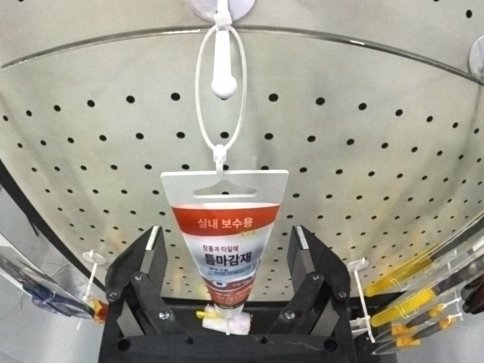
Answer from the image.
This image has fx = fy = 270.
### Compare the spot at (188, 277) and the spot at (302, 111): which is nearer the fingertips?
spot at (302, 111)

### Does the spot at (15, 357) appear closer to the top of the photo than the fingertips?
no

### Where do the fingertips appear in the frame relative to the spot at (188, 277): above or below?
above

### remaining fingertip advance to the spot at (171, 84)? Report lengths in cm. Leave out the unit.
2.6

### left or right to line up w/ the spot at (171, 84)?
left

